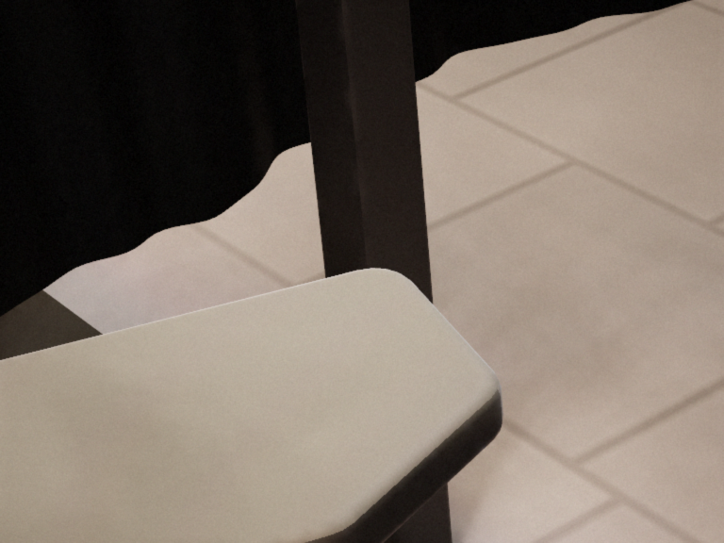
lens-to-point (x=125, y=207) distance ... 140 cm
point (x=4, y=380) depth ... 55 cm
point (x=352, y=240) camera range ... 139 cm
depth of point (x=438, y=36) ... 160 cm
